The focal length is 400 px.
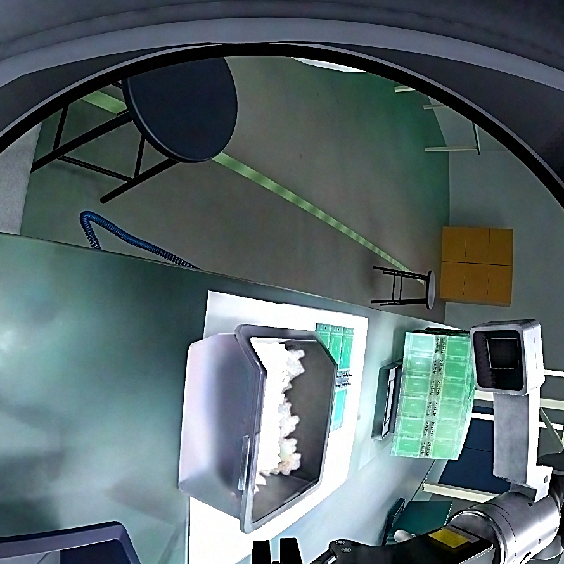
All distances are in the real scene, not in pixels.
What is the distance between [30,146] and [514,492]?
2.703 feet

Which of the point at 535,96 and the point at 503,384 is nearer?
the point at 535,96

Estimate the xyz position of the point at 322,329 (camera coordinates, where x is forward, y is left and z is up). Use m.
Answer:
(0.502, -0.052, -0.060)

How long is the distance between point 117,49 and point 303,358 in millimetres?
374

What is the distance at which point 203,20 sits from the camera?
15 mm

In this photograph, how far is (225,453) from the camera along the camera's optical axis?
0.879 ft

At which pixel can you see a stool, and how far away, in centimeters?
(199, 127), 71.2 centimeters

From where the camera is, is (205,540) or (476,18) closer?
(476,18)

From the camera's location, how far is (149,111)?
1.982 feet

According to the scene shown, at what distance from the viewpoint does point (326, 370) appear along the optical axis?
0.364m

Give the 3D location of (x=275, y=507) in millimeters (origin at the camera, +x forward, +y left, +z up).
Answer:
(282, 4, -181)

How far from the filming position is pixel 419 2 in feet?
0.050

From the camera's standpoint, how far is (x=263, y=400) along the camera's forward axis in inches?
10.16

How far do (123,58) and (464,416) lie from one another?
0.899m

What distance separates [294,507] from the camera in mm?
475

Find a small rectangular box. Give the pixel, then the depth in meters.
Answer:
(387, 384), 0.741 meters

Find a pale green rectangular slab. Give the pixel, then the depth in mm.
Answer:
(426,372), 787 mm

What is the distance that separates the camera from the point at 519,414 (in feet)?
0.692

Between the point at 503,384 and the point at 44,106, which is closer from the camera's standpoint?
the point at 44,106

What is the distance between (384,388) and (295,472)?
0.428m
